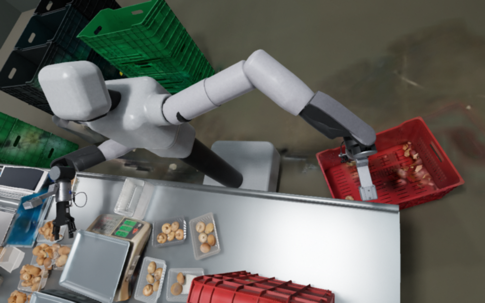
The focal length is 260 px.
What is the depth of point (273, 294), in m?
0.631
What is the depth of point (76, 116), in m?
0.697
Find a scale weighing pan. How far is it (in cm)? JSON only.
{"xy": [87, 271], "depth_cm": 114.7}
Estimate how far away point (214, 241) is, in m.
1.061
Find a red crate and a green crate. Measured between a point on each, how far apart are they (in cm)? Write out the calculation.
Red crate: at (417, 124), depth ≈ 143.3 cm
Green crate: at (160, 40), depth ≈ 174.1 cm
Offset across the image ≈ 162.8 cm
Depth offset = 174.1 − 143.3 = 30.8 cm
Total distance = √(offset across the image² + depth offset²) = √(162.8² + 30.8²) = 165.7 cm
